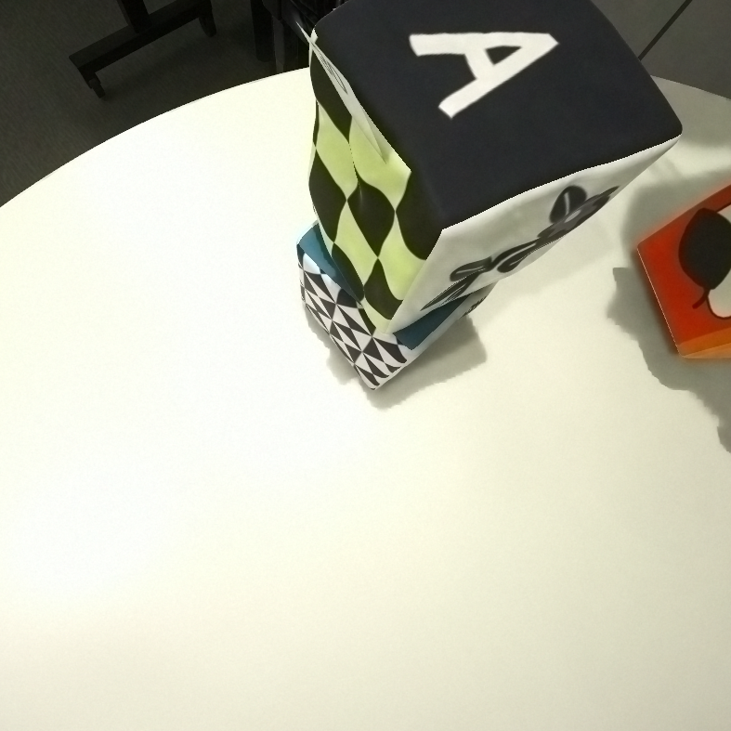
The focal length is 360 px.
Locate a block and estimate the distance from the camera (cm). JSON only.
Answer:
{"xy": [429, 147], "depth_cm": 8.6}

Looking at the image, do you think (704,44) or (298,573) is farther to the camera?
(704,44)

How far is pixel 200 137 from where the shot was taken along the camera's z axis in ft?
0.83

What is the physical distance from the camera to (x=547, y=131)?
9.4 centimetres

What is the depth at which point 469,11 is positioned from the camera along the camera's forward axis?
0.10 metres

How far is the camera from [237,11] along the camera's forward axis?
1187 mm

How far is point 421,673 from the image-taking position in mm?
210

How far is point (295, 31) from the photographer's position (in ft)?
1.11

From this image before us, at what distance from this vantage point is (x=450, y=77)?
93 mm

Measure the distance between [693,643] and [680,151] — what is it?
1.108 ft

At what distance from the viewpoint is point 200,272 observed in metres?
0.23

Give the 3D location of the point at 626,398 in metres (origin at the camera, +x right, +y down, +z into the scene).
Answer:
(0.167, 0.021, 0.259)

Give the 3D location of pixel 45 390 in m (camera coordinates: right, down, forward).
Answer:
(-0.206, 0.016, 0.205)

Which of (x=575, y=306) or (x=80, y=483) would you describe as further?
(x=575, y=306)

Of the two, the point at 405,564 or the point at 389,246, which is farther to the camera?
the point at 405,564

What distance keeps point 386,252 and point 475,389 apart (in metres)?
0.16

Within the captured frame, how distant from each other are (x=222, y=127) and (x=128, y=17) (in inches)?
48.68

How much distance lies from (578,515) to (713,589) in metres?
0.08
